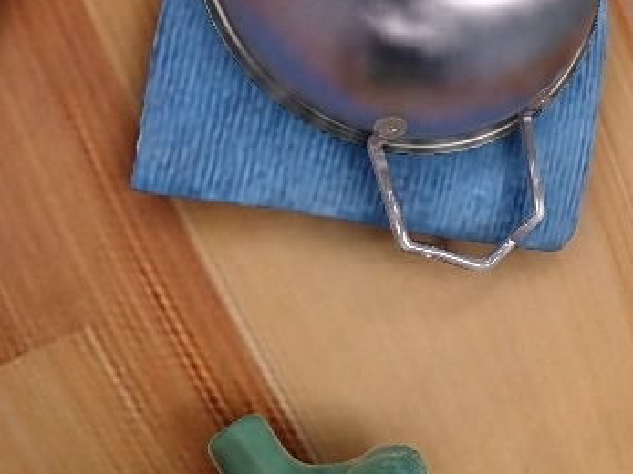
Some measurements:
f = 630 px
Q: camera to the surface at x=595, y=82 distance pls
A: Around 0.137 m.
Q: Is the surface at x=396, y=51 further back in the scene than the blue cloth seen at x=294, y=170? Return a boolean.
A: False
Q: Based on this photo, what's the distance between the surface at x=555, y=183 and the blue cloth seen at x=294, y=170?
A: Around 0.061 m.
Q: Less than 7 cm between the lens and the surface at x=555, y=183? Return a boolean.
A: False
